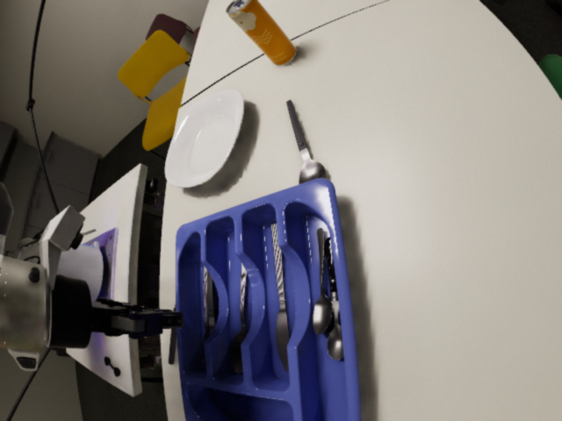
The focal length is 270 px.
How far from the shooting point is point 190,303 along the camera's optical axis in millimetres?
400

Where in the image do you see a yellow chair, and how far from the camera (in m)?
(146, 60), 1.279 m

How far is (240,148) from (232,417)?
1.508ft

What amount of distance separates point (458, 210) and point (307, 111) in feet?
0.89

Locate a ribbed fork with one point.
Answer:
(205,296)

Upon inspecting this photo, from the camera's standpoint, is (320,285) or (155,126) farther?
(155,126)

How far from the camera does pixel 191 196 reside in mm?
509

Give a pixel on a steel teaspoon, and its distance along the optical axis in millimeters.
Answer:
[320, 324], 296 millimeters

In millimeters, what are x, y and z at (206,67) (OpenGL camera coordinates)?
(-205, 394, -647)

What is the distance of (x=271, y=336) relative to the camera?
33.5cm

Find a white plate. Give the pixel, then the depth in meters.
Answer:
(207, 132), 0.535 meters

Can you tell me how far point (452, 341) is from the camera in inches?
8.67

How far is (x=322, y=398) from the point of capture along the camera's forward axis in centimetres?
27.2

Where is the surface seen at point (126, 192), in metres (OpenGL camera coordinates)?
(-0.428, 0.050, -0.653)

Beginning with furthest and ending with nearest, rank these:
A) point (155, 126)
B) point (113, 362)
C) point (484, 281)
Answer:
point (155, 126) → point (113, 362) → point (484, 281)

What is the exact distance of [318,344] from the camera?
0.30m

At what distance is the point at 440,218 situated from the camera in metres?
0.27

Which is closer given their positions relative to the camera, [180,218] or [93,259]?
[180,218]

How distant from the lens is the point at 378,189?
316 mm

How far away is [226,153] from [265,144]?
6.6 centimetres

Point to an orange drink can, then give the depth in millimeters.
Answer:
(260, 19), 377 millimeters

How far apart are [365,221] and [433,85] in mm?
219
